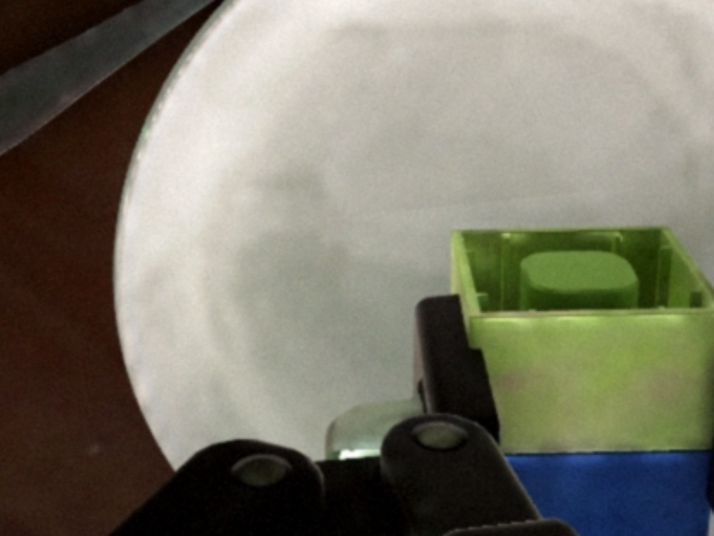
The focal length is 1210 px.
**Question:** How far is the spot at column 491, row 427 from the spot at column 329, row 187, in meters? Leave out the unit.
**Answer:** 0.096

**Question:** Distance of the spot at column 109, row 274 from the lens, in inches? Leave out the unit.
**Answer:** 10.3

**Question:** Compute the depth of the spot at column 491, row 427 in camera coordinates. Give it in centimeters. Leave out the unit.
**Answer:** 13.1

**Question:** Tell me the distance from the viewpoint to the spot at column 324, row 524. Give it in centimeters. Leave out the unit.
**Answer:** 12.1

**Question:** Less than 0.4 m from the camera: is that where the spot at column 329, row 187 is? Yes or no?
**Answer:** yes

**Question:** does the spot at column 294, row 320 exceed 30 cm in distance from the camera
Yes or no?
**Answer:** no

